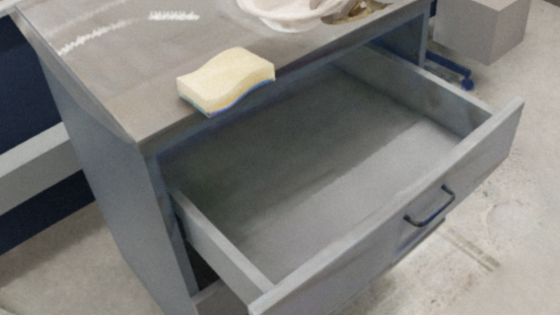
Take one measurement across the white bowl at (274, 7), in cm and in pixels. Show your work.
Physical size: about 14.1 cm
Edges: (237, 1), (342, 1)
Apparent size = 342 - 237 = 105 px
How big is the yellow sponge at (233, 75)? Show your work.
Physical size: about 11.4 cm
Edges: (188, 101), (263, 59)
Apparent size = sqrt((263 - 188)^2 + (101 - 59)^2) = 86 px
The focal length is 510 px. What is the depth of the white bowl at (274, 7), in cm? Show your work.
Depth = focal length * physical size / apparent size = 510 * 14.1 / 105 = 68.5 cm
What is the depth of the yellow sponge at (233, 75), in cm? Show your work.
Depth = focal length * physical size / apparent size = 510 * 11.4 / 86 = 67.6 cm
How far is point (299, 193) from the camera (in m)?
0.85
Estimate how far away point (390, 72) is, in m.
1.00
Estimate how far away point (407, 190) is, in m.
0.68
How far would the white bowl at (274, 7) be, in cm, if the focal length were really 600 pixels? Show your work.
Depth = focal length * physical size / apparent size = 600 * 14.1 / 105 = 80.6 cm
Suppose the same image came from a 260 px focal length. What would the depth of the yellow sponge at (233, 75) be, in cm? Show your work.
Depth = focal length * physical size / apparent size = 260 * 11.4 / 86 = 34.5 cm
